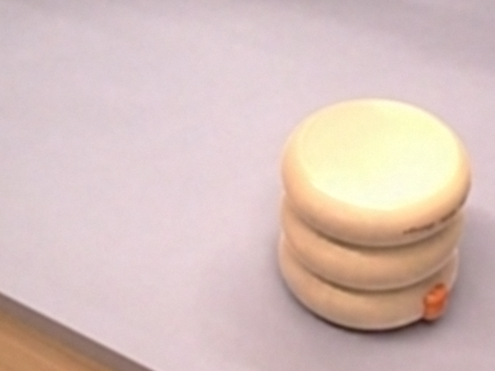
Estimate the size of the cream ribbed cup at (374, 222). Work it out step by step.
Real size ≈ 12.8 cm
Opposite edges: (372, 328), (377, 99)
Size in the image = √((377 - 372)² + (328 - 99)²) = 229 px
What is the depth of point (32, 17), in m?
0.833
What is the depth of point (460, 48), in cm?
79.2
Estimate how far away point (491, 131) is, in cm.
70.8
